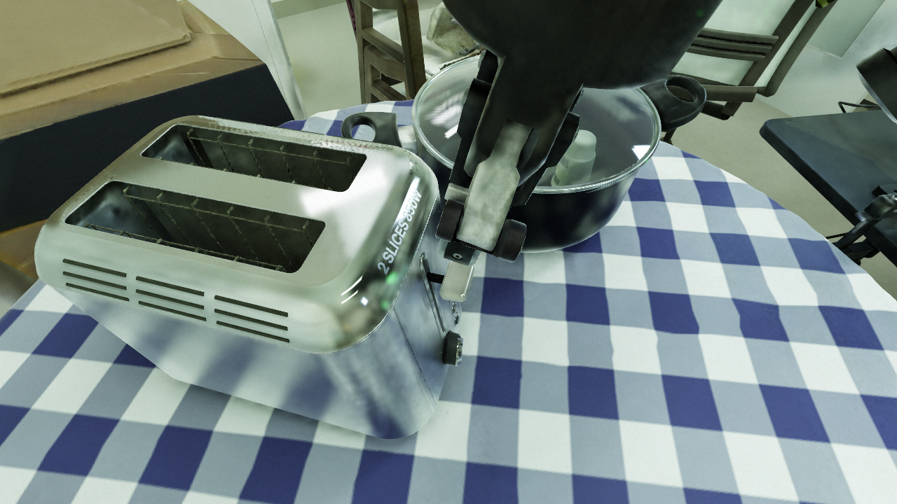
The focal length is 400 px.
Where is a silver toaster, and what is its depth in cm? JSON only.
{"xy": [326, 323], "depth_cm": 18.3}
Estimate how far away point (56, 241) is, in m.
0.207
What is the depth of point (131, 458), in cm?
31.4
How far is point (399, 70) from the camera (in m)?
0.905
